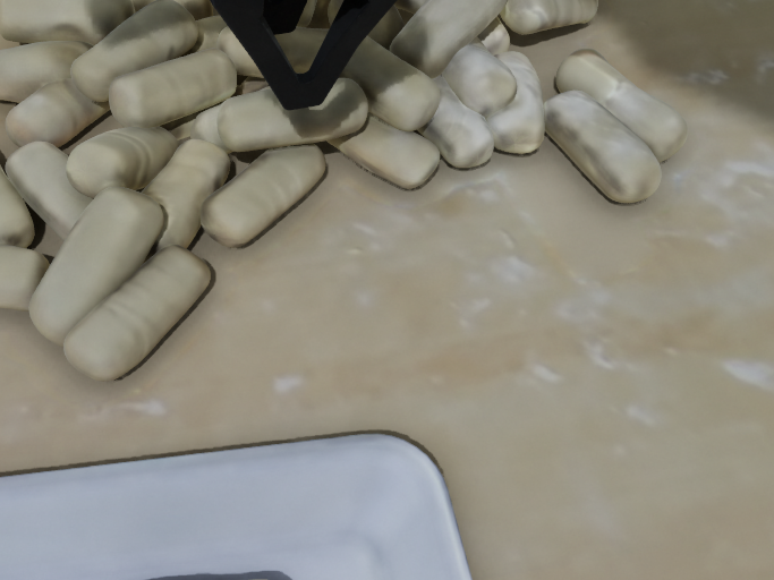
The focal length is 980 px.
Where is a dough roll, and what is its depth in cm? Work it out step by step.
Location: (120, 324)
Edge pixels: (80, 371), (196, 254)
Apparent size = √((196 - 80)² + (371 - 254)²) = 165 px
Real size ≈ 6.5 cm
Distance from the camera = focal length · real size / apparent size = 980 · 6.5 / 165 = 38.6 cm
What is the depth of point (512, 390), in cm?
37.2
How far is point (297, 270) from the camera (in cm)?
41.0
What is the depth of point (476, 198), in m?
0.44
